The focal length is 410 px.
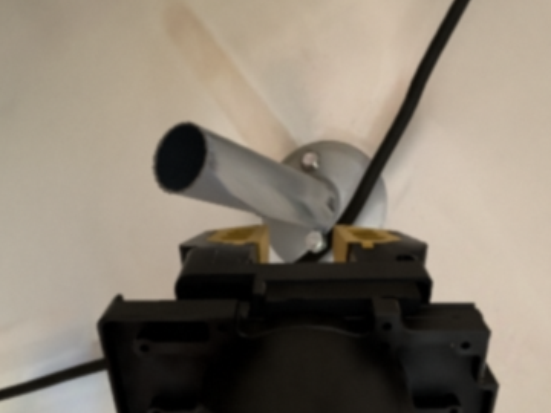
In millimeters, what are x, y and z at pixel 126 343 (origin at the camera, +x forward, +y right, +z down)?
(111, -38, 36)

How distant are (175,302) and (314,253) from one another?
0.12 metres

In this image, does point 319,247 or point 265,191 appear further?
point 319,247

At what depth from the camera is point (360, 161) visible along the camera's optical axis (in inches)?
8.61

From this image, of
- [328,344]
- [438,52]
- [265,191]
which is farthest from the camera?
[438,52]

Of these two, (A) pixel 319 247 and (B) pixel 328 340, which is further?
(A) pixel 319 247

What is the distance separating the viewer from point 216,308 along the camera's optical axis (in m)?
0.10

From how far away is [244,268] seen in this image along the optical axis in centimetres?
11.7

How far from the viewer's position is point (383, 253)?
0.13 m

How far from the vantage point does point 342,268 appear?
115mm

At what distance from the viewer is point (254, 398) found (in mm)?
86

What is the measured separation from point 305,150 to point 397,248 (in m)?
0.12

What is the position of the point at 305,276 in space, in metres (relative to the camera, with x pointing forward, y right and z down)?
(0.112, 0.009, 0.019)

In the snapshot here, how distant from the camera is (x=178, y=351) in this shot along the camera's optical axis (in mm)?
106

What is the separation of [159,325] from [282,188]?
82 mm

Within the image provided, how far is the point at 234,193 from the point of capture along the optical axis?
153 millimetres
